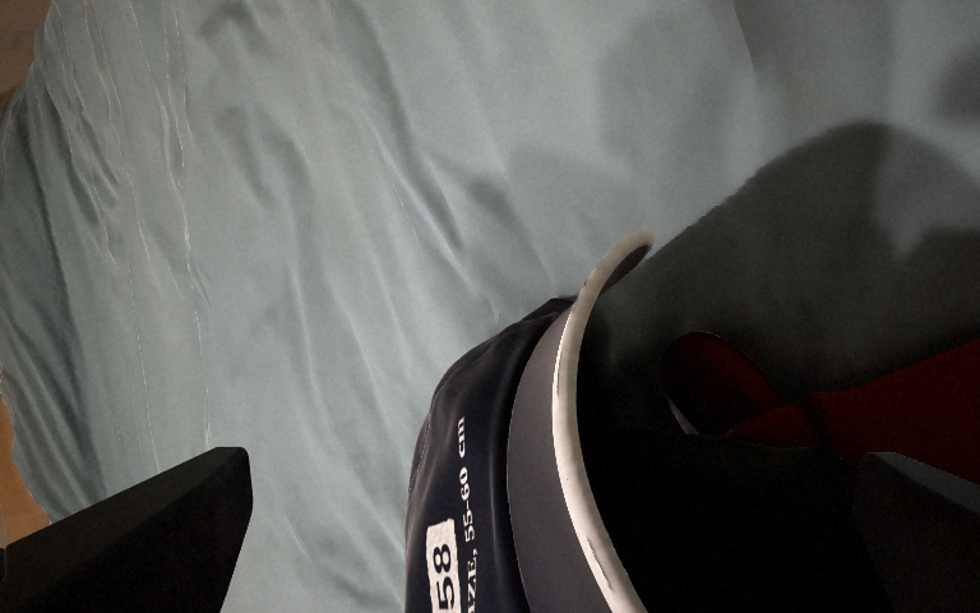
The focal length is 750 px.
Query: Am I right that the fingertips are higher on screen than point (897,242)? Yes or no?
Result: no
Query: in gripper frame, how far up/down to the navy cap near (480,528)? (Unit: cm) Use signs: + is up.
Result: -6.3
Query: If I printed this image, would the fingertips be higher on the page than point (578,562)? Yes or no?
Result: yes
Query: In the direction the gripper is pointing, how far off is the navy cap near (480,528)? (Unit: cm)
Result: 8.2
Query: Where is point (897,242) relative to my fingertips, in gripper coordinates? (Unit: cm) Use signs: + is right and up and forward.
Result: (9.1, 1.6, 8.8)
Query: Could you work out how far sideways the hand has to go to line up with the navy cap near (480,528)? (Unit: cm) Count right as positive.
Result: -1.2
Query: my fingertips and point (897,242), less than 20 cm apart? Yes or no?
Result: yes
